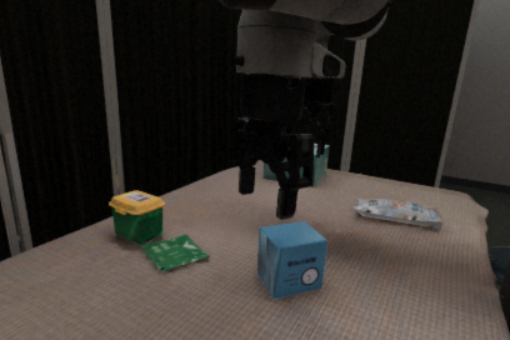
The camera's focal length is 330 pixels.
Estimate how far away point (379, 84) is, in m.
1.65
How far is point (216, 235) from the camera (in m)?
0.65
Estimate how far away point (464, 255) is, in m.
0.62
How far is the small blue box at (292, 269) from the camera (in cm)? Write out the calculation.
Real span ≈ 10.6 cm
Opposite edges: (292, 222), (292, 295)
Span in pixels = 295 - 222 = 73 px
Depth = focal length · real span / span in pixels = 330 · 10.6 / 73 = 47.9 cm
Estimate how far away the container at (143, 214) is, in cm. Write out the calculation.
Real span ≈ 9.1 cm
Opposite edges: (113, 222), (162, 211)
Span in pixels = √((162 - 113)² + (222 - 211)²) = 50 px
Depth = focal length · real span / span in pixels = 330 · 9.1 / 50 = 60.1 cm
